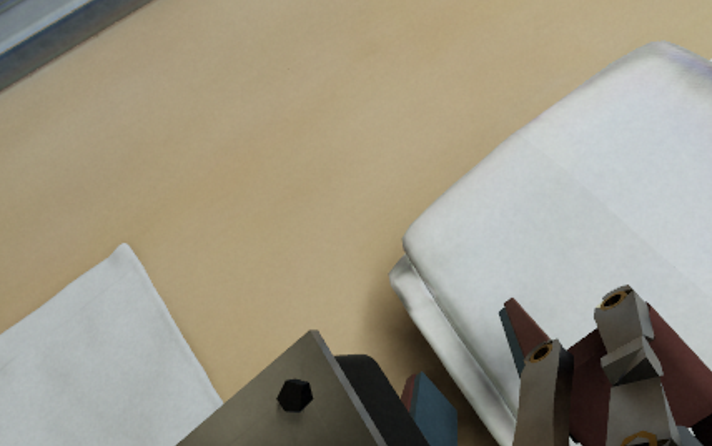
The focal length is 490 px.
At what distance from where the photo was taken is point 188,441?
2.57 inches

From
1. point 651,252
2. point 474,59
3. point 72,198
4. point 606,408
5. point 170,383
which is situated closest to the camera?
point 606,408

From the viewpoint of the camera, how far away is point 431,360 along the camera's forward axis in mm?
246

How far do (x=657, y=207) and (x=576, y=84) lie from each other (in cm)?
14.9

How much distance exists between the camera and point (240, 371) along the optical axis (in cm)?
27.1

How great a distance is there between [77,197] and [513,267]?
0.35 m

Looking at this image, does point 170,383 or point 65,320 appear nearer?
point 170,383

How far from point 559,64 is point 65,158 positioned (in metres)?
0.40

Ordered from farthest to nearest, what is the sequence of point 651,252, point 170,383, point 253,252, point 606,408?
point 253,252, point 170,383, point 651,252, point 606,408

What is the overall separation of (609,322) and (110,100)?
47.3 centimetres

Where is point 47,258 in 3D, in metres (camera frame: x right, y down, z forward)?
(-0.230, 0.027, 0.362)

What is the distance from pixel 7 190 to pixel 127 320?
0.712 feet

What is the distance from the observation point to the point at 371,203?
12.16 inches

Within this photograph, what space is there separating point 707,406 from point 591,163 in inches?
5.09

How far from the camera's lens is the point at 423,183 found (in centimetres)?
30.6

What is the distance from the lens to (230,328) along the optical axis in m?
0.29

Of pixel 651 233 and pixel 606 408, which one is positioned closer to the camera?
pixel 606 408

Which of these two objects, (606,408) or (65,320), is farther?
(65,320)

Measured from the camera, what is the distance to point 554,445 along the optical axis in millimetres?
78

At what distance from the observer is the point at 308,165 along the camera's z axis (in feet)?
1.12

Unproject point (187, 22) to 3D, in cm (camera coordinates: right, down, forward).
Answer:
(-17.1, -20.3, 49.5)

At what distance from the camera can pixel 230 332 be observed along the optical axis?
0.29 m

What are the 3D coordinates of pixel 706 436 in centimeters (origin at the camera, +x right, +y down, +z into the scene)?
(6.7, 4.1, 9.7)
